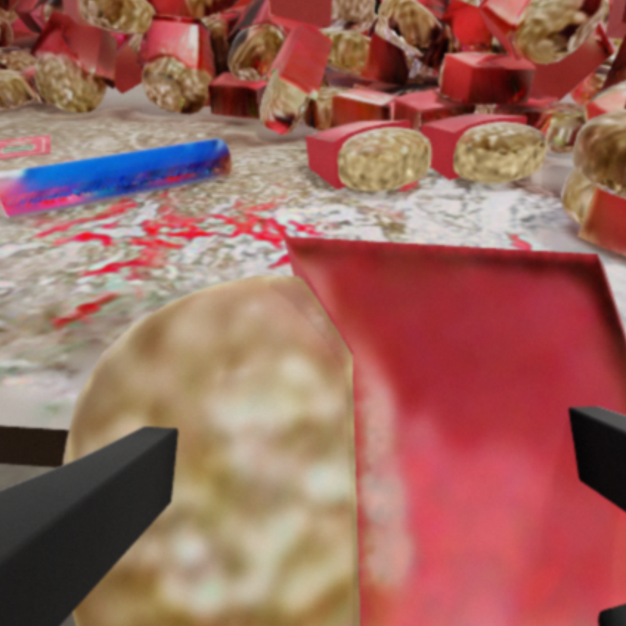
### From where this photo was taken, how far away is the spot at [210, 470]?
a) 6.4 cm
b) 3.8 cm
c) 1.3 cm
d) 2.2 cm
a) 6.4 cm

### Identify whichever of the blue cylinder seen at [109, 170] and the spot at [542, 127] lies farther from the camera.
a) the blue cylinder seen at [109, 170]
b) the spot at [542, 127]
b) the spot at [542, 127]

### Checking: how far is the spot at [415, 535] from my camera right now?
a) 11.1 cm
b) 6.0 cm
b) 6.0 cm

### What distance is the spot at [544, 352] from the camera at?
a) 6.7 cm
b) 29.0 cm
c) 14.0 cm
a) 6.7 cm

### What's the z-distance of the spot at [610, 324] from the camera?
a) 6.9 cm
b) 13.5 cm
a) 6.9 cm

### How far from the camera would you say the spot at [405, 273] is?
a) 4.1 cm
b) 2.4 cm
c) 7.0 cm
c) 7.0 cm

